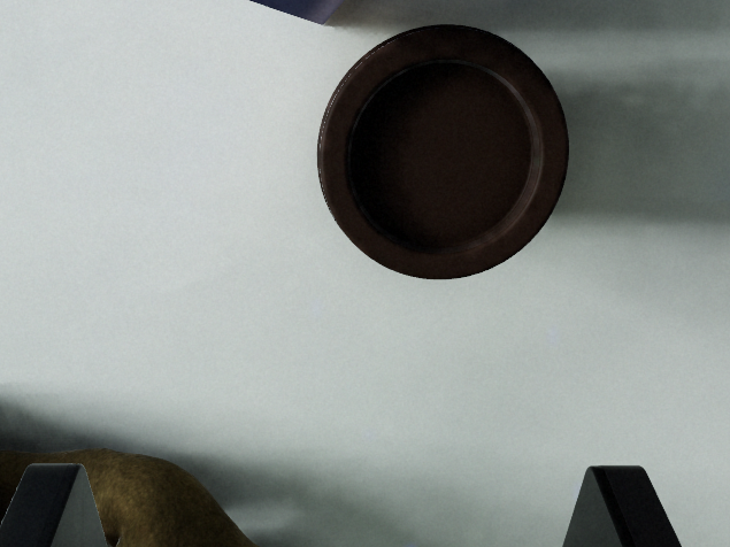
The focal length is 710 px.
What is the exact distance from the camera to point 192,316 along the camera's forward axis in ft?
0.69

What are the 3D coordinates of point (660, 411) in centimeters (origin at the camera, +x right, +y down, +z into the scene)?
(8.8, 4.2, 21.8)

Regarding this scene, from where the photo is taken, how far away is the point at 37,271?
0.21 metres

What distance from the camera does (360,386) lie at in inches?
8.53

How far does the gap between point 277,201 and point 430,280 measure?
1.94 inches

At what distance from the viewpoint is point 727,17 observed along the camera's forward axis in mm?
190

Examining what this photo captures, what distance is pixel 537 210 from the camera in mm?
146

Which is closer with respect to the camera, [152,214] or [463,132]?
[463,132]

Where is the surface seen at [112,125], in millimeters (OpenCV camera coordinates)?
(-71, -41, 198)

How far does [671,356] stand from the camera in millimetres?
213

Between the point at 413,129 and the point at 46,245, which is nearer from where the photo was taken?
the point at 413,129

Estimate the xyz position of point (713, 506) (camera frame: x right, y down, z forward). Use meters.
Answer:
(0.108, 0.073, 0.225)

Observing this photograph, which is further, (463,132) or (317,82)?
(317,82)

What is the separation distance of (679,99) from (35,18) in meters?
0.17

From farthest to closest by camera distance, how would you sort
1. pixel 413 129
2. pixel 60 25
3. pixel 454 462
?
1. pixel 454 462
2. pixel 60 25
3. pixel 413 129

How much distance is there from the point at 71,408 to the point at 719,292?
19.7cm

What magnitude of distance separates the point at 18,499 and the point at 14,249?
144mm

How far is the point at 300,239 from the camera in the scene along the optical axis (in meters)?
0.20

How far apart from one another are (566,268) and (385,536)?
103 millimetres

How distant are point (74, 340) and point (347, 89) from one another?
0.414 ft

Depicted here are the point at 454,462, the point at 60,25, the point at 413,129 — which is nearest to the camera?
the point at 413,129

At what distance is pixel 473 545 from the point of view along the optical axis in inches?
9.05

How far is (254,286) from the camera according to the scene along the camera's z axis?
0.21 meters
